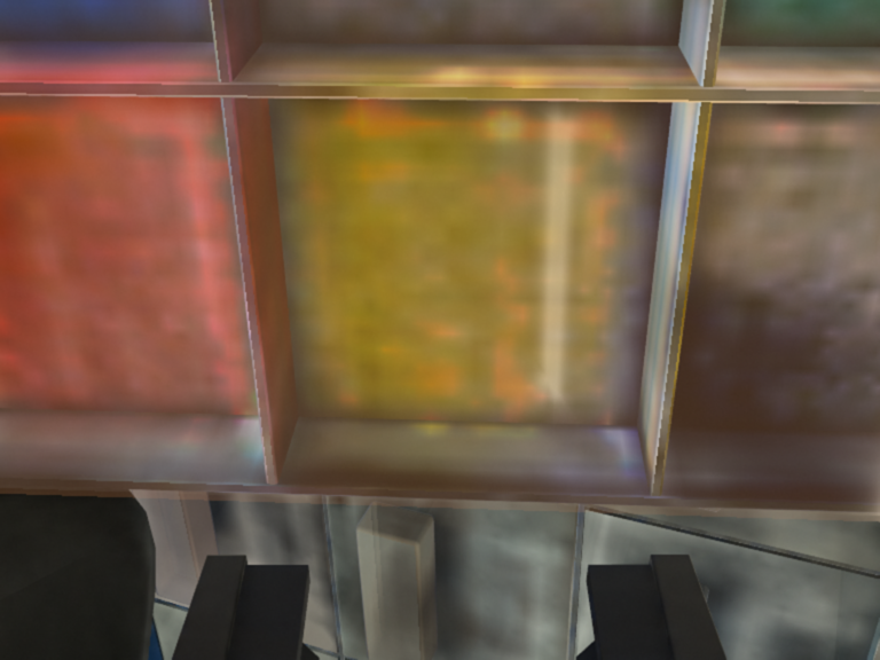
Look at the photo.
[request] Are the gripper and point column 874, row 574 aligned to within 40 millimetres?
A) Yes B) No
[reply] B) No
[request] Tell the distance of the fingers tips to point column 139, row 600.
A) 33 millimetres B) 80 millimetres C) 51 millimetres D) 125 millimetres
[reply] C) 51 millimetres
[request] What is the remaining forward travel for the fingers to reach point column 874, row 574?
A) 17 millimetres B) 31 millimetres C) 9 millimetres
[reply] B) 31 millimetres
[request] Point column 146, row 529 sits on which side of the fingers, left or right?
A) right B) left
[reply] B) left
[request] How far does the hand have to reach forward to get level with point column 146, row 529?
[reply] 26 millimetres
